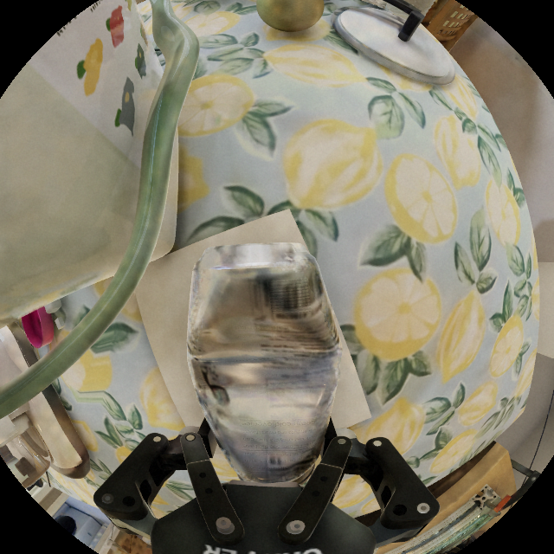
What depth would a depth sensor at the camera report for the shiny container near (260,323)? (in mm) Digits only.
94
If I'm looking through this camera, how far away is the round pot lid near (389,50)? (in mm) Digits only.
127
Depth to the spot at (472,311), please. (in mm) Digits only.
154
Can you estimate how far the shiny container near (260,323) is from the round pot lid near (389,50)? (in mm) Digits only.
280
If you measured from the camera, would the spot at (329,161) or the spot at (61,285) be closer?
spot at (61,285)
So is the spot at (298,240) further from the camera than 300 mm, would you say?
Nope.
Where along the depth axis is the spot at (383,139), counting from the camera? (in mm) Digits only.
146
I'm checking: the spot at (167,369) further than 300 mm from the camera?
Nope.
